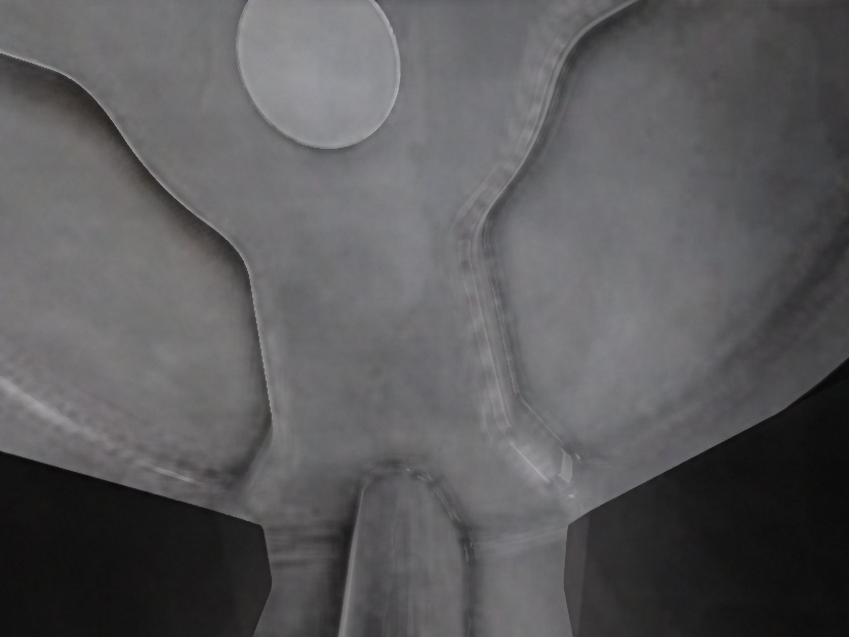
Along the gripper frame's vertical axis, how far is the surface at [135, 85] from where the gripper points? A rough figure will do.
Up: 6 cm
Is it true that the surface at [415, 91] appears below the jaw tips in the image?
No
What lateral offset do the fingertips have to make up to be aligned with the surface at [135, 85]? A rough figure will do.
Left: 4 cm
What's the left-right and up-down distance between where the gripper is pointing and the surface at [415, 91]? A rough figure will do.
Left: 0 cm, up: 6 cm
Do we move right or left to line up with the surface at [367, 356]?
Left
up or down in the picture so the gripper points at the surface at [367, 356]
Up
